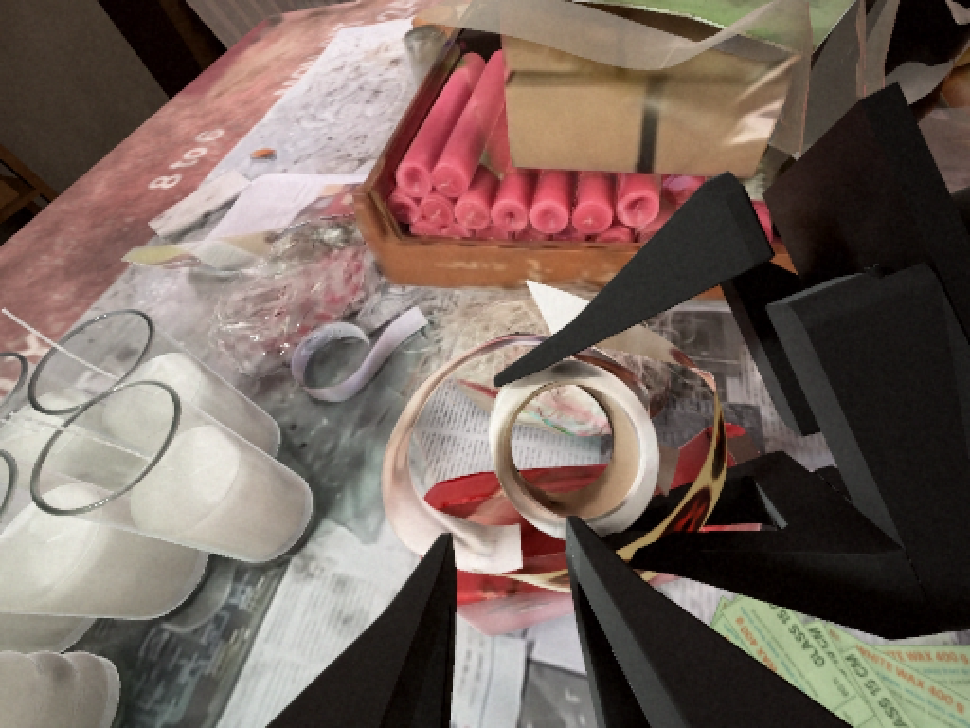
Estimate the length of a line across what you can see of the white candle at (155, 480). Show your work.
True size ≈ 8.3 cm
Edges: (143, 534), (177, 392)
Size in pixels = √((177 − 143)² + (534 − 392)²) = 146 px
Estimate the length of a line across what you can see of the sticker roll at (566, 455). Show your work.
True size ≈ 5.1 cm
Edges: (504, 490), (649, 411)
Size in pixels = √((649 − 504)² + (490 − 411)²) = 165 px
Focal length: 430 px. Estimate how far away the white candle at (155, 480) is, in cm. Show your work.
Distance = focal length × true size / size in pixels = 430 × 8.3 / 146 = 24.4 cm
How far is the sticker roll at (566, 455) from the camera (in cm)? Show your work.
Distance = focal length × true size / size in pixels = 430 × 5.1 / 165 = 13.3 cm
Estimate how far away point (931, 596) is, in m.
0.08
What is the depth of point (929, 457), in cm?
8.3
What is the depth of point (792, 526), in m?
0.10
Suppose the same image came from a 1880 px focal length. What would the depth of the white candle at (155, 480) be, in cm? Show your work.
Distance = focal length × true size / size in pixels = 1880 × 8.3 / 146 = 106.9 cm
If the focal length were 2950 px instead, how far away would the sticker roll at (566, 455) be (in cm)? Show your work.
Distance = focal length × true size / size in pixels = 2950 × 5.1 / 165 = 91.2 cm
